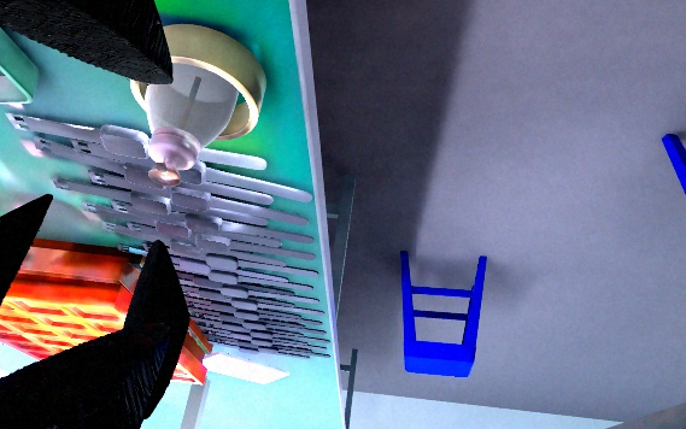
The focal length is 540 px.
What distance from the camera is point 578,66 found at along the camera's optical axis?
4.394 ft

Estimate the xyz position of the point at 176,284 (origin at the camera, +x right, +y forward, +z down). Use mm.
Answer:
(-96, 318, 41)

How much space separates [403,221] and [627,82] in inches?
39.39

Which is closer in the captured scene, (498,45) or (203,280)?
(203,280)

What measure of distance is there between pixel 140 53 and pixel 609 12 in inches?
50.77

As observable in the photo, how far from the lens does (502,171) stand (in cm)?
177.5

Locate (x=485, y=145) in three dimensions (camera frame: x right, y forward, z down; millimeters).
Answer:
(441, 1664, -215)

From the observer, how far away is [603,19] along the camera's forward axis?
1209mm

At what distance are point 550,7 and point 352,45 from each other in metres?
0.476

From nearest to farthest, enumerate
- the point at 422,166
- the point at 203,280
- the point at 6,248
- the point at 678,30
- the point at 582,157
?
the point at 6,248
the point at 203,280
the point at 678,30
the point at 582,157
the point at 422,166

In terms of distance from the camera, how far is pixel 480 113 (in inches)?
60.65

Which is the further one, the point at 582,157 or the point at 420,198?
the point at 420,198

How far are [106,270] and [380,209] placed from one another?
4.644 ft

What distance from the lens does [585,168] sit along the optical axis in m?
1.700

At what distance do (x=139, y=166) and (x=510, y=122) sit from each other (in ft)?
4.038

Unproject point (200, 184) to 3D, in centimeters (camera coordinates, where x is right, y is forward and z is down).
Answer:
(-15.3, 58.9, -3.2)

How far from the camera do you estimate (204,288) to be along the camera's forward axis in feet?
2.879

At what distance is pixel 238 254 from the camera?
29.39 inches

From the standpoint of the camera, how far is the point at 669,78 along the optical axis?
4.375ft

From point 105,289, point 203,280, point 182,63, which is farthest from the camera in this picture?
point 203,280

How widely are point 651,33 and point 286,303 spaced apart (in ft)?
3.385

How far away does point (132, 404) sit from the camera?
15.2cm

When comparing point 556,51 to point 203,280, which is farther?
point 556,51
